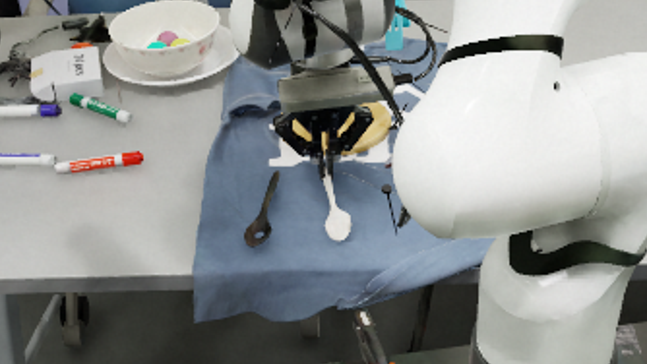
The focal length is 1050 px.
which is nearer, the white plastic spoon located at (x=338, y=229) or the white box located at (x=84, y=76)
The white plastic spoon
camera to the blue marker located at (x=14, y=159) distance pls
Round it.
1.5 metres
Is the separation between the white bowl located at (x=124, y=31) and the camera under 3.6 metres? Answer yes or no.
Yes
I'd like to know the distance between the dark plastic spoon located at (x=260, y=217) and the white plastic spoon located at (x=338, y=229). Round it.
0.1 metres
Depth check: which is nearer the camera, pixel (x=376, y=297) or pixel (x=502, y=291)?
Pixel (x=502, y=291)
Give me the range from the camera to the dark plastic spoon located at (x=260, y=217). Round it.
1.3 metres
